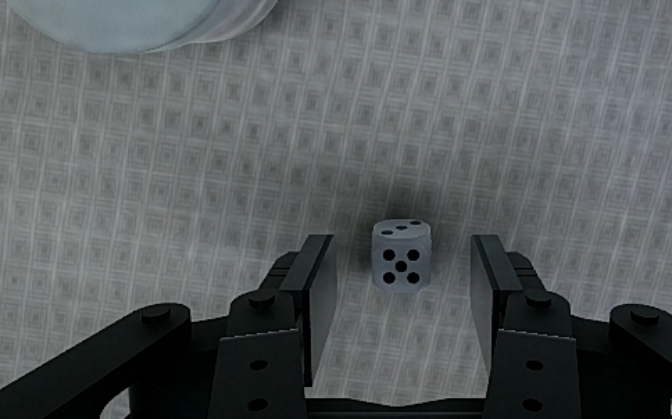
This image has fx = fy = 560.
Figure out the depth difference between the point at (x=52, y=293) and the closer white die at (x=407, y=240)

Depth difference is 3.7 cm.

Any idea how far the point at (x=32, y=393) is from the white die at (x=407, y=240)?

Just about 9.1 cm.

Depth of the point at (x=32, y=393) from the viewer?

9.5 cm.

The point at (x=389, y=294): less than 8 cm from camera? (Y/N)

N.

What's the spatial distance between the point at (x=9, y=136) and the point at (x=52, y=293)?

Estimated: 5.0 cm.

Say how far the point at (x=531, y=122) is from the point at (x=432, y=132).

About 2.9 cm.

If I'm looking through this camera, how far away is the point at (x=9, y=136)?

Depth: 17.9 cm.

Please report the distance between the lens and the point at (x=432, y=132).

Looks like 16.2 cm.

